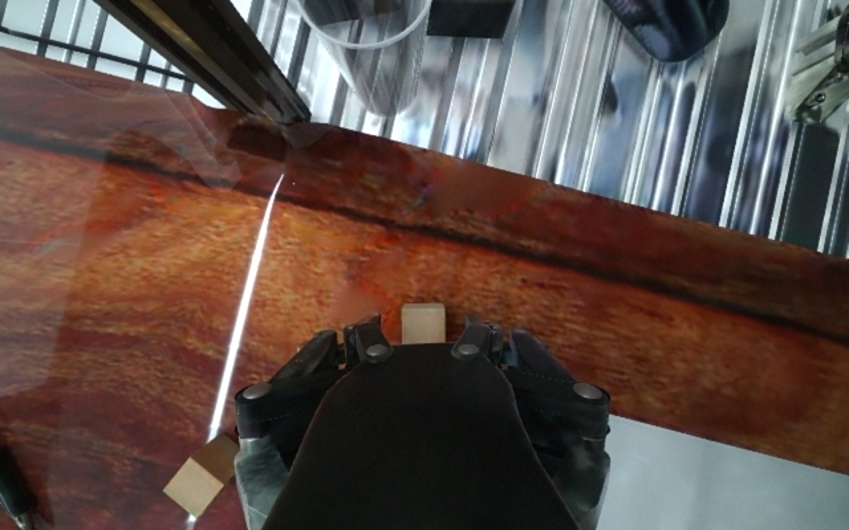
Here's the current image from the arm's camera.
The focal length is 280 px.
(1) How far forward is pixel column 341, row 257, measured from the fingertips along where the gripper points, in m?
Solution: That'd be 0.029 metres.
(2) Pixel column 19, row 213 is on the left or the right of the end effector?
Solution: I'd say left.
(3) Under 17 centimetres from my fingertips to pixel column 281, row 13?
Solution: Nope
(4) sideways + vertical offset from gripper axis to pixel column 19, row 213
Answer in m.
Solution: The gripper should go 0.320 metres to the left and 0.076 metres up.
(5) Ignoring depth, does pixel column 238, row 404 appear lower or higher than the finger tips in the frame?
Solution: In the frame, pixel column 238, row 404 appears lower than the finger tips.
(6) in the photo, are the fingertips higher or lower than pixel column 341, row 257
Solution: In the photo, the fingertips appear lower than pixel column 341, row 257.
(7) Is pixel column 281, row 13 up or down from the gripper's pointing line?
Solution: In the tool frame, pointing straight at pixel column 281, row 13 requires the gripper to move up.
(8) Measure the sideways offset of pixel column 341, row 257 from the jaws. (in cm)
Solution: That's 6.5 centimetres to the left.
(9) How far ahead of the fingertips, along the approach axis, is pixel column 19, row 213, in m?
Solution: I'd say 0.036 metres.
